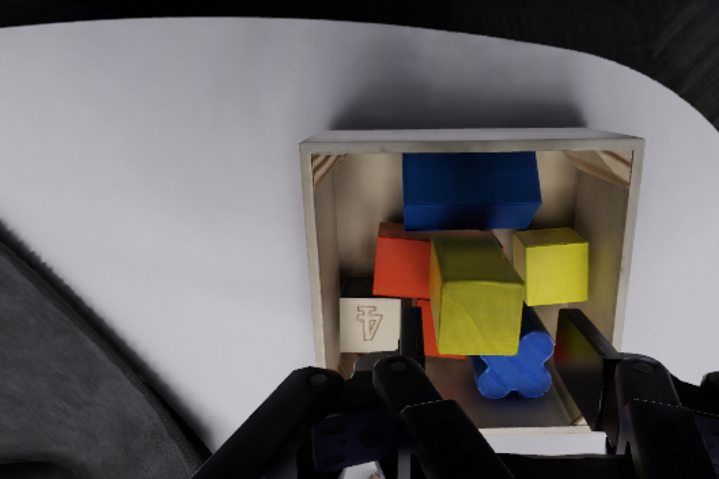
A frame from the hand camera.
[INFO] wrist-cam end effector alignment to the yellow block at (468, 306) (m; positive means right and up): (-0.006, 0.005)
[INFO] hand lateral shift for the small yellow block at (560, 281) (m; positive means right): 0.046
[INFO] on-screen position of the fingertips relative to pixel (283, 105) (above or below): below
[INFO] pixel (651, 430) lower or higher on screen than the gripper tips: lower
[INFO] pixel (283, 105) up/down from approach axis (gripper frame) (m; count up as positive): 0.071
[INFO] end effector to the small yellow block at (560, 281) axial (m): 0.066
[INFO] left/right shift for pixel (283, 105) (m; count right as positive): -0.086
